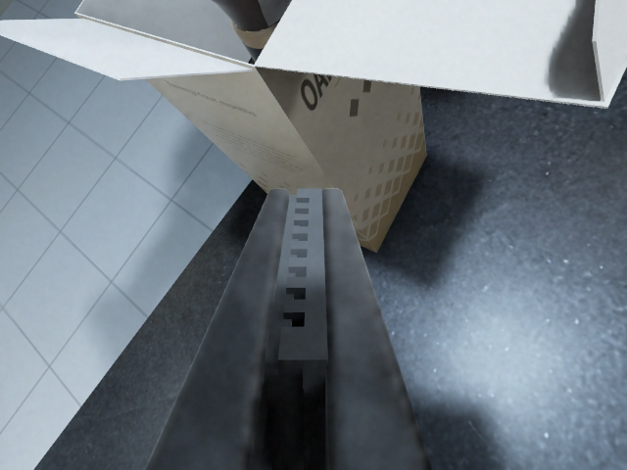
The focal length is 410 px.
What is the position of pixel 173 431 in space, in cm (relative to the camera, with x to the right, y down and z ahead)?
(-0.9, 1.3, 2.7)

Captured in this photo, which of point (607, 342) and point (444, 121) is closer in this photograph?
point (607, 342)

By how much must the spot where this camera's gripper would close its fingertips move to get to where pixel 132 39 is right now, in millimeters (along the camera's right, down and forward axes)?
(-64, -74, 76)

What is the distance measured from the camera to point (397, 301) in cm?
34.4

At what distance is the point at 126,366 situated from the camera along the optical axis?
405 millimetres

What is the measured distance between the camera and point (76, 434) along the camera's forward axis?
0.40 metres

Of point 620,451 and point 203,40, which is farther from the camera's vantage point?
point 620,451

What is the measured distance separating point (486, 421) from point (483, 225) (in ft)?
0.50

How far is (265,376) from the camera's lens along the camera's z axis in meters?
0.03

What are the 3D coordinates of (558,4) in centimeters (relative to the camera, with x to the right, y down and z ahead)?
(5.2, -4.9, 8.7)

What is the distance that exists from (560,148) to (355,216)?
0.653 ft

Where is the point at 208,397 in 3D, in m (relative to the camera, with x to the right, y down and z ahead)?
(-0.008, 0.012, 0.029)

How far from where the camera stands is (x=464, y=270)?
1.097ft

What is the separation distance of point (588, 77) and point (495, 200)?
0.930ft

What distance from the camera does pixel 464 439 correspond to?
301mm

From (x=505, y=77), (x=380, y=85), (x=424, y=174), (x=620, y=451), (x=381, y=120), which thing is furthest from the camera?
(x=424, y=174)

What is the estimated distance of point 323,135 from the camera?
19.1 centimetres

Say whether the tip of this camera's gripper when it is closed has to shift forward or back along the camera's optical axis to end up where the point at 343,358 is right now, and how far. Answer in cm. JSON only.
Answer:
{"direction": "back", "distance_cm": 3.9}

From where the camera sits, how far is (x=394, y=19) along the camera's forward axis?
10.9 centimetres

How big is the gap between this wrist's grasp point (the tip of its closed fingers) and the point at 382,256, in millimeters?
294

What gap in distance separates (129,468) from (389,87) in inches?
15.46

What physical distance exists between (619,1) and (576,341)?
0.29m

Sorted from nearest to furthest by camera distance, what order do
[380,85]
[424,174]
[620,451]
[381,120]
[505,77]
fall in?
[505,77] → [380,85] → [381,120] → [620,451] → [424,174]

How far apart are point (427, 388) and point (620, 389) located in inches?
5.09

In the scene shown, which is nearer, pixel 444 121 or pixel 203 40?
pixel 203 40

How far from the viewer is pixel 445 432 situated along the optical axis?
0.31 meters

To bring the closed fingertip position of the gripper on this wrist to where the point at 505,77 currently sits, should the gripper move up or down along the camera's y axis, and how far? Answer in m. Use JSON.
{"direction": "up", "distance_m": 0.037}
